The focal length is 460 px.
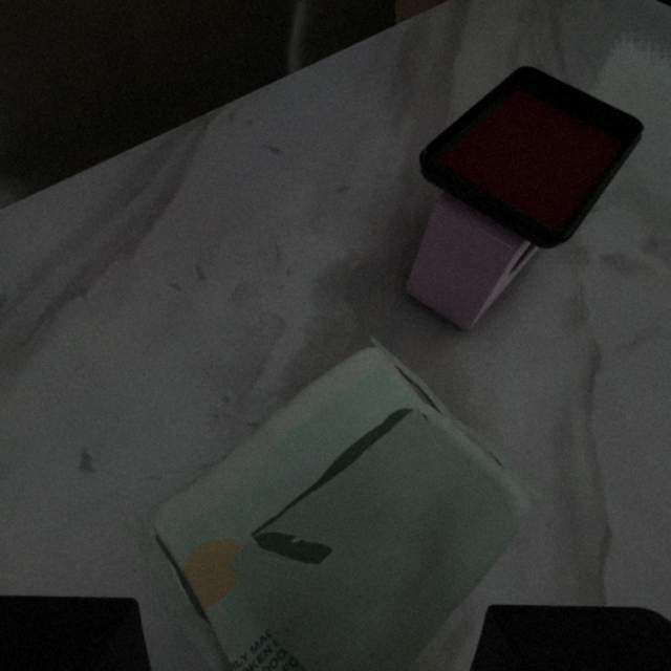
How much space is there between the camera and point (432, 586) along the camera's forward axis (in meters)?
0.134

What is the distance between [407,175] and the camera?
489 mm

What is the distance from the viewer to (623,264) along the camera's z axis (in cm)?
43.2

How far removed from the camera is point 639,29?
72.0cm

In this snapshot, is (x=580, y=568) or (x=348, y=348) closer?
(x=580, y=568)

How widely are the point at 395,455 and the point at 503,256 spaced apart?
188 mm

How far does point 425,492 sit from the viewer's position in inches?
6.11

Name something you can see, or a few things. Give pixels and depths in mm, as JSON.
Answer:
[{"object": "pink tissue box", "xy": [468, 260], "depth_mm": 320}]

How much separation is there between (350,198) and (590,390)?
0.917ft

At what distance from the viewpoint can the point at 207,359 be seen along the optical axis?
0.353 m

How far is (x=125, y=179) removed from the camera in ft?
1.518

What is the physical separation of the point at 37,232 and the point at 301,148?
0.275m

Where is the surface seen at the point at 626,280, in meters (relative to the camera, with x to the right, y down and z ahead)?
(0.267, -0.051, 0.421)

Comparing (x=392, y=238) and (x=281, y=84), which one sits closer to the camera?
(x=392, y=238)

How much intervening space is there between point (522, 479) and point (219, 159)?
44.6 cm

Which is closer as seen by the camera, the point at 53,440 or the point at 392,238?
the point at 53,440

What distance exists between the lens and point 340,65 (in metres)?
0.611

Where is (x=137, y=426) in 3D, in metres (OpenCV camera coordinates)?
(-0.138, 0.063, 0.320)
